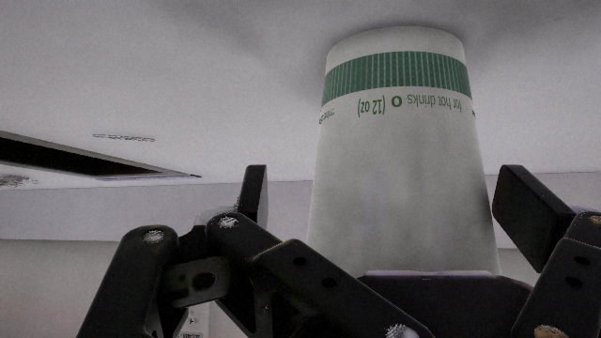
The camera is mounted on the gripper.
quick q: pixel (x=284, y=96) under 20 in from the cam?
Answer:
yes
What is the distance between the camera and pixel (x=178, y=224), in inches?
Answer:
Depth: 28.2 in.
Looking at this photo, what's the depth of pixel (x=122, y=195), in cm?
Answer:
Roughly 76.1 cm from the viewpoint.
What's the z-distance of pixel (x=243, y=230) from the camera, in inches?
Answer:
That's 4.3 in.
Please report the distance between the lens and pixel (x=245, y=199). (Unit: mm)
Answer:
128 mm from the camera.
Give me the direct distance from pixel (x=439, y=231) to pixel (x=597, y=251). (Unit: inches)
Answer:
They're about 1.9 in apart.
